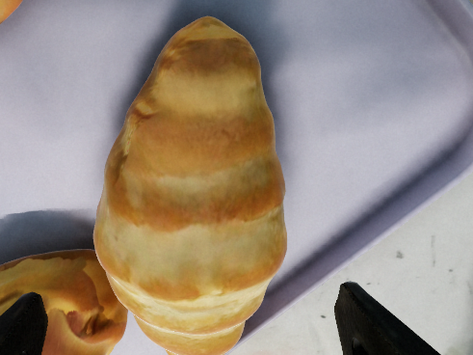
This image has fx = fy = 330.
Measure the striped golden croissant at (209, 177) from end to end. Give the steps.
Real span ≈ 8.8 cm
Endpoints: (134, 318), (261, 82)
Apparent span = √((261 - 134)² + (318 - 82)²) = 268 px
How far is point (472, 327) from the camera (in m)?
0.169
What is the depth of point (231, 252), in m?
0.097
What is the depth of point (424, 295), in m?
0.162
